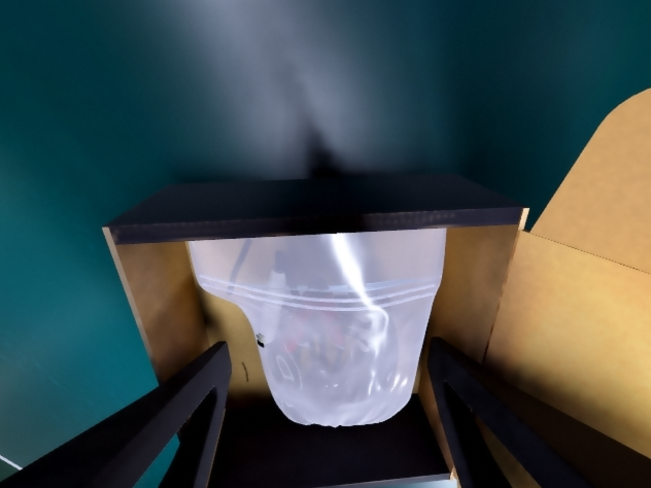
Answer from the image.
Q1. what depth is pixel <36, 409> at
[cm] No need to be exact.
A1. Roughly 14 cm

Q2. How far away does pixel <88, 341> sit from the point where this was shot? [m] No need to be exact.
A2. Roughly 0.13 m

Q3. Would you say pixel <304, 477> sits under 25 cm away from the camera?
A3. Yes

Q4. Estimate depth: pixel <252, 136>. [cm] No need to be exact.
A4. Roughly 10 cm

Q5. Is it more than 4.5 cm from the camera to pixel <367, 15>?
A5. Yes

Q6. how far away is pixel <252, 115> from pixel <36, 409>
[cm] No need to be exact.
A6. Roughly 17 cm

